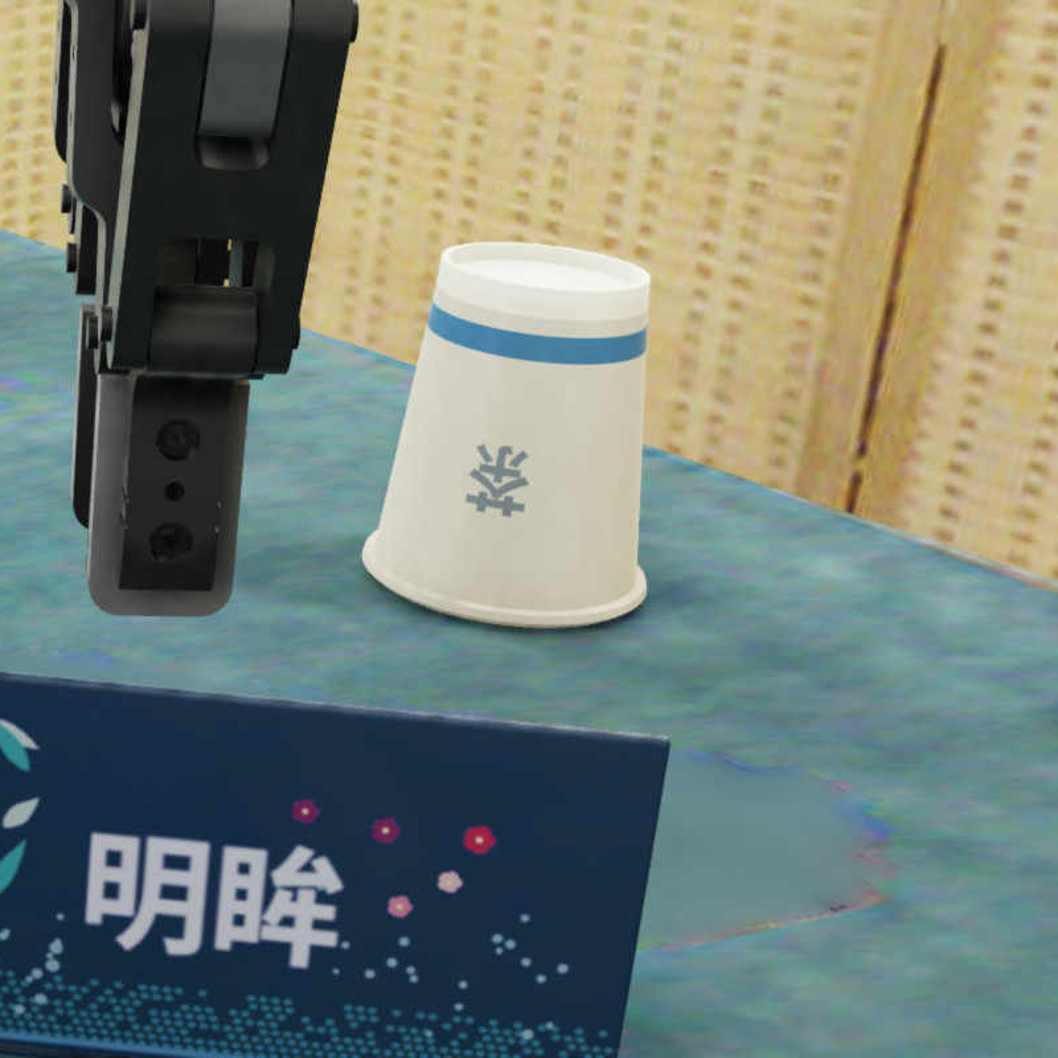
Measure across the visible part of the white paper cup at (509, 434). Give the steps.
Real size ≈ 6.0 cm
Opposite edges: (400, 433), (642, 436)
Apparent size = √((642 - 400)² + (436 - 433)²) = 242 px
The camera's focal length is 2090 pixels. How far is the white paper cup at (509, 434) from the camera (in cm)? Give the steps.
Depth = focal length · real size / apparent size = 2090 · 6.0 / 242 = 51.8 cm
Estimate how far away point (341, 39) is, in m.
0.247
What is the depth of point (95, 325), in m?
0.298
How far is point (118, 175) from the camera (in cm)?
29.0
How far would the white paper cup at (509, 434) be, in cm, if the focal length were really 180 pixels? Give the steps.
Depth = focal length · real size / apparent size = 180 · 6.0 / 242 = 4.5 cm
